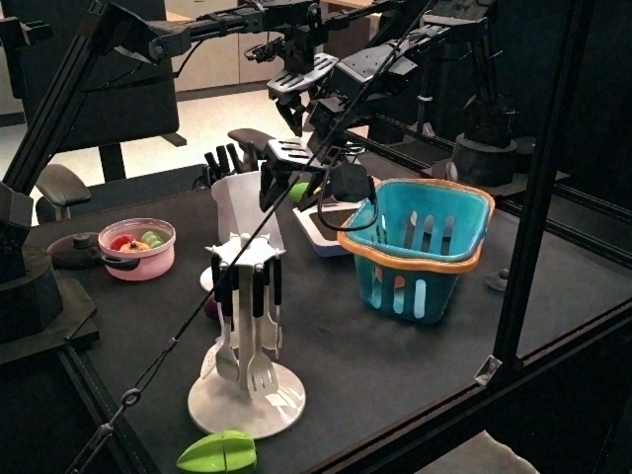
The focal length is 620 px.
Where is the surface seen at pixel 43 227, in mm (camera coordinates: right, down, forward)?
(-486, -17, 1114)

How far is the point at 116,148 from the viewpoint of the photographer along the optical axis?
6.591ft

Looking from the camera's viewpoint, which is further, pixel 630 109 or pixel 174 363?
pixel 630 109

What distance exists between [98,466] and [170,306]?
0.295 metres

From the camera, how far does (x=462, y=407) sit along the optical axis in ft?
2.409

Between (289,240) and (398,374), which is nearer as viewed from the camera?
(398,374)

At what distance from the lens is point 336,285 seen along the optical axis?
0.972 m

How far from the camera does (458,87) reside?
1.503 m

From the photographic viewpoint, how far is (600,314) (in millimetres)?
891

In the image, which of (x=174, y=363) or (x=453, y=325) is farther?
(x=453, y=325)

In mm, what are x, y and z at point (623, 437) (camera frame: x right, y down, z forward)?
(631, 412, 1278)

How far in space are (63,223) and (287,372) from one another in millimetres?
588

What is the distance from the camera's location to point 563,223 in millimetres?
1155

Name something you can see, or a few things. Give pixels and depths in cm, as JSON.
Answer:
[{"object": "green toy vegetable", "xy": [240, 455], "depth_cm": 62.3}, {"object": "white utensil", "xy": [276, 267], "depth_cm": 64.9}, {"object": "pink pot", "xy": [125, 262], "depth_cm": 92.3}, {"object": "blue basket", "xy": [394, 196], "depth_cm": 102.4}, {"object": "toy turner", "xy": [259, 283], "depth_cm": 62.8}]

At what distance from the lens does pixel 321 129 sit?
2.704 ft

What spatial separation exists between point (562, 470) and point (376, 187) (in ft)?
3.265

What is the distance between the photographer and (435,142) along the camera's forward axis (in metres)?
1.581

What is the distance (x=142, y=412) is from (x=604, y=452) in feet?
3.826
